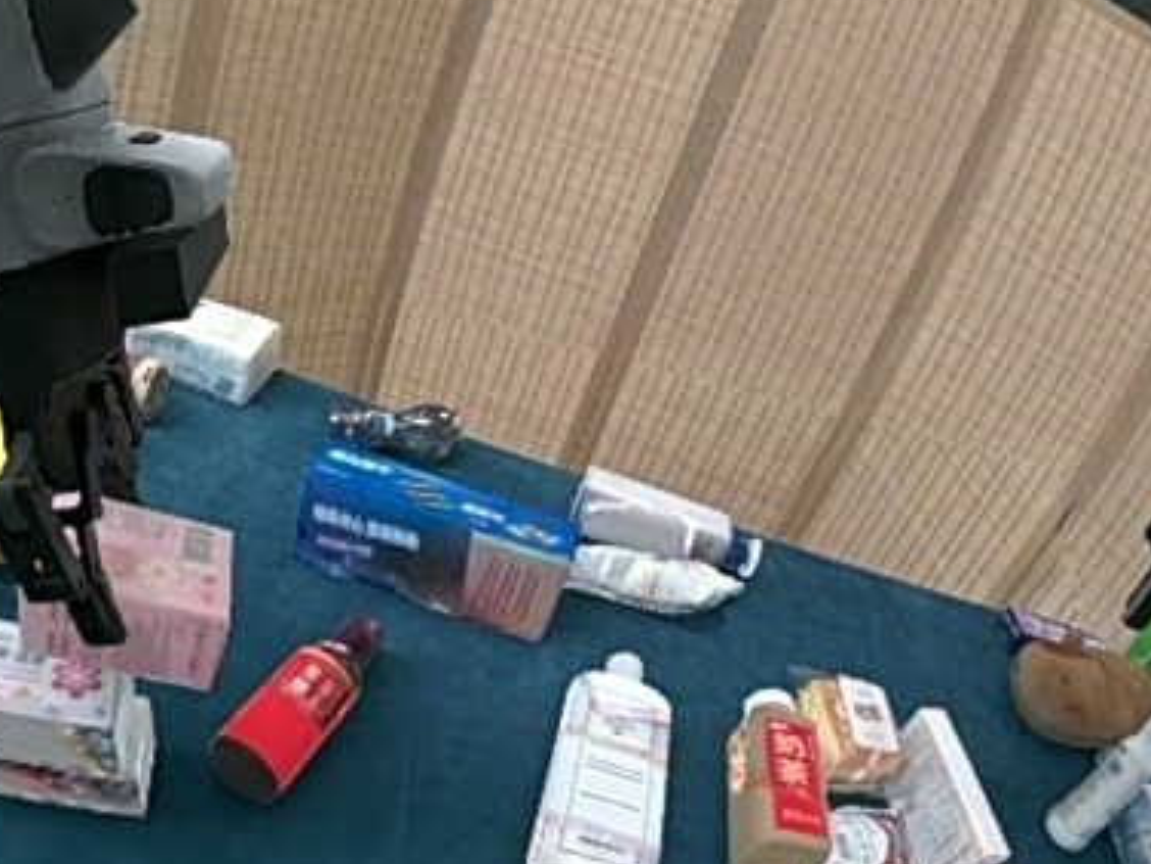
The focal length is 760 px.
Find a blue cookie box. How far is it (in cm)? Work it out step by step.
Position in the image: (344, 507)
Opposite edges: (300, 494), (562, 586)
Apparent size = √((562 - 300)² + (586 - 494)²) = 278 px
Actual size ≈ 21.1 cm
Depth = focal length × actual size / apparent size = 760 × 21.1 / 278 = 57.7 cm
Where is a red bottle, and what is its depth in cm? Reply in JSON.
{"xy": [261, 746], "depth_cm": 37.2}
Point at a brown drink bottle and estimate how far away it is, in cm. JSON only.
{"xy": [760, 828], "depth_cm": 43.4}
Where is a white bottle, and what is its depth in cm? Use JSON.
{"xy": [604, 715], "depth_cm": 50.4}
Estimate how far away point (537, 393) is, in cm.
155.8
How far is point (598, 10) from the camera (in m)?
1.222
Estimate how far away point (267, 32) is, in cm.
103.9
